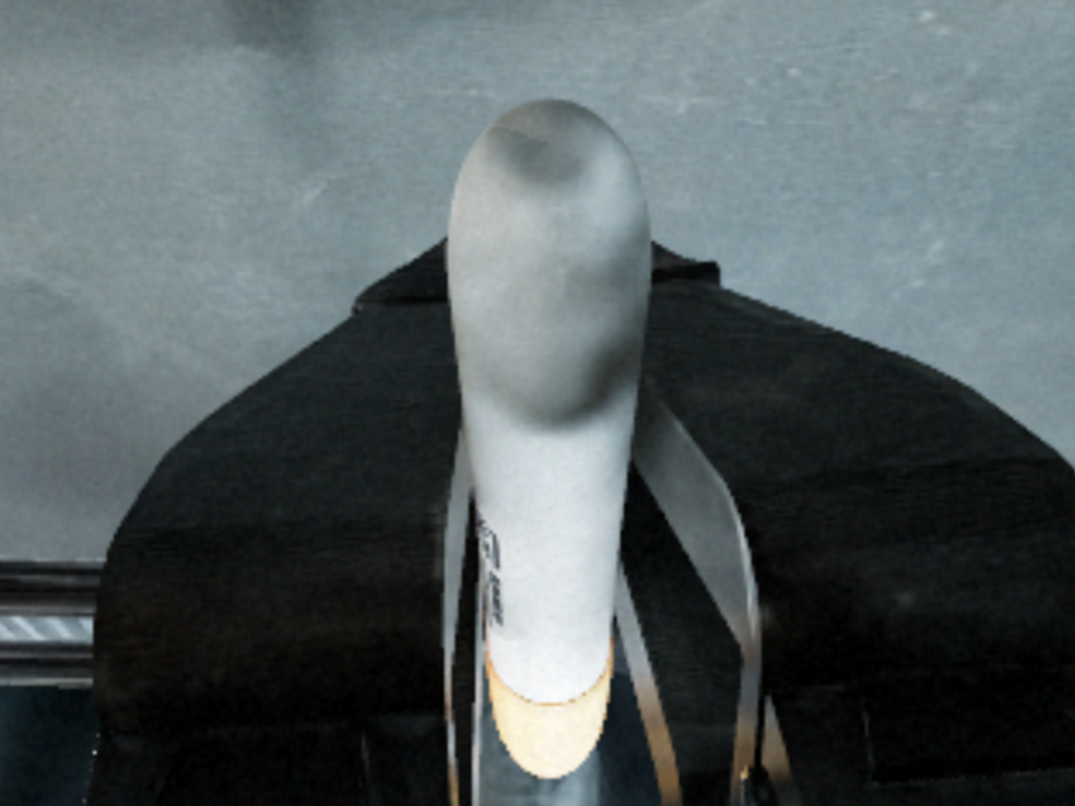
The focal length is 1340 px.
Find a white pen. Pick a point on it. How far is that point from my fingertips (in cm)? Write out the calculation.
Where the fingertips would meet: at (508, 238), depth ≈ 15.2 cm
White pen: at (528, 260), depth ≈ 6.5 cm
Ahead = object depth − fingertip depth = 6.5 − 15.2 = -8.7 cm
Right of the fingertips ≈ -0.3 cm
Down from the fingertips ≈ 0.2 cm
Straight-line distance = √(ahead² + right² + down²) = √((-8.7)² + (-0.3)² + 0.2²) = 8.7 cm
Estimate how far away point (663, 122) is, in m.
0.260
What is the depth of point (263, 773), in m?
0.072
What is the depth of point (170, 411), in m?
0.405
